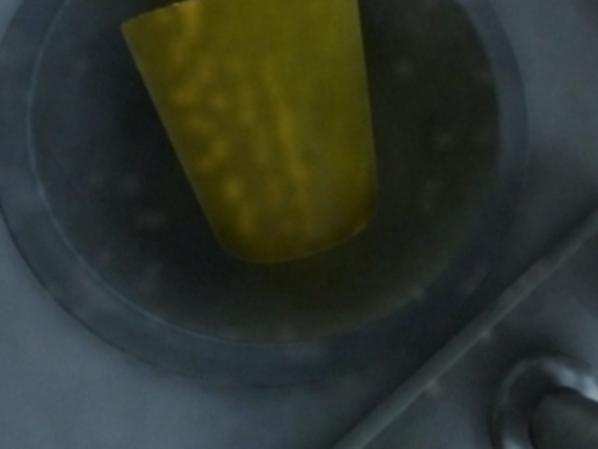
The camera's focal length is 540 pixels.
Q1. Depth check: is the surface at x=195, y=248 in front of the yellow cup at x=278, y=105 from the camera's point of view? Format: JSON
A1. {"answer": false}

Q2. Work out how far the surface at x=146, y=360 is from the camera's viewpoint. I need it in millimetres. Format: JSON
A2. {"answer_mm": 165}

Q3. distance camera the surface at x=580, y=173
I need it in millimetres. Format: JSON
A3. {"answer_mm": 173}

Q4. i need the depth for the surface at x=236, y=99
I need it in millimetres. Format: JSON
A4. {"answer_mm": 158}

Q5. How much distance separates the camera from the surface at x=437, y=338 in millimetres? Format: JSON
A5. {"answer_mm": 168}

Q6. distance from camera to the surface at x=70, y=231 in millimetres? Format: JSON
A6. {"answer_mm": 173}

Q7. What's the distance to the surface at x=466, y=44 from the camera position in millimetres? Format: JSON
A7. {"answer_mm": 183}

Q8. What is the true 3D distance from the surface at x=580, y=173 to the yellow cup at x=278, y=105 in millimetres? Format: JSON
A8. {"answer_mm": 106}

